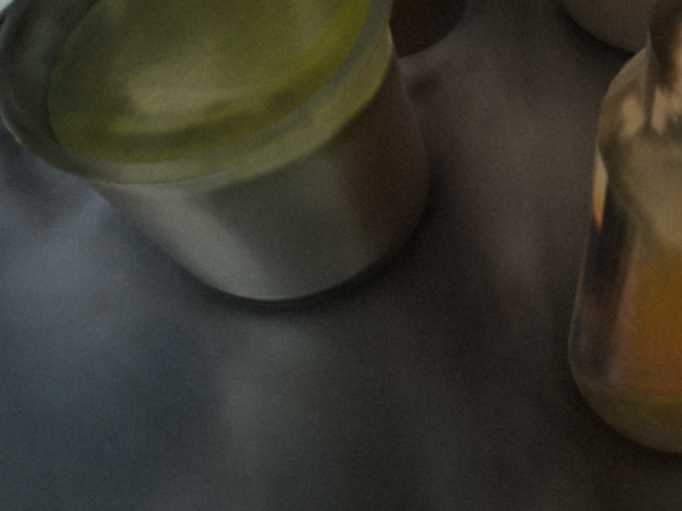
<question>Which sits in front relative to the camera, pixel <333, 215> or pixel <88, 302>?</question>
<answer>pixel <333, 215></answer>
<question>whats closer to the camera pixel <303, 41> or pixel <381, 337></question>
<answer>pixel <303, 41></answer>
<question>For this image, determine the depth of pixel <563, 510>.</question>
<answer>approx. 9.9 in</answer>
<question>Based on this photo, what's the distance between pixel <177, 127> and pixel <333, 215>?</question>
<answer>approx. 1.9 in</answer>
